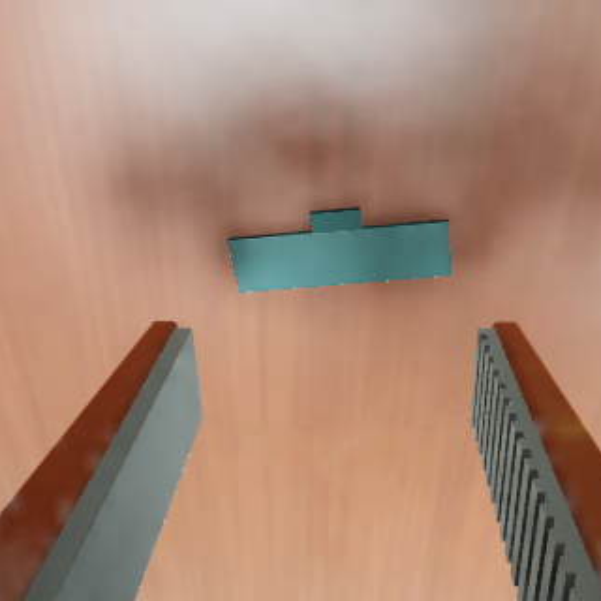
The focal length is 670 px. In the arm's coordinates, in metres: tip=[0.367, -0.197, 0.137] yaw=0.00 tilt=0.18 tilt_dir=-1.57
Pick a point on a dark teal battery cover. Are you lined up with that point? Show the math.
Dark teal battery cover: at (260, 269)
Spot straight below the gripper: (340, 255)
Offset right in the picture ≈ -0.020 m
Offset up in the picture ≈ -0.004 m
Picture right, in the arm's axes = (cos(yaw), sin(yaw)) = (cos(0.00), sin(0.00)) = (1.000, 0.000)
Picture up, in the arm's axes = (-sin(yaw), cos(yaw)) = (0.000, 1.000)
Move = offset right · picture right + offset up · picture up = -0.020 · (1.000, 0.000) + (-0.004) · (0.000, 1.000) = (-0.020, -0.004) m
Target = tip + move = (0.367, -0.197) + (-0.020, -0.004) = (0.347, -0.201) m
Distance to move = √((-0.020)² + (-0.004)²) = 0.02040 m
Lined up (within 0.02 m)? 0.02040 ≥ 0.02, so no
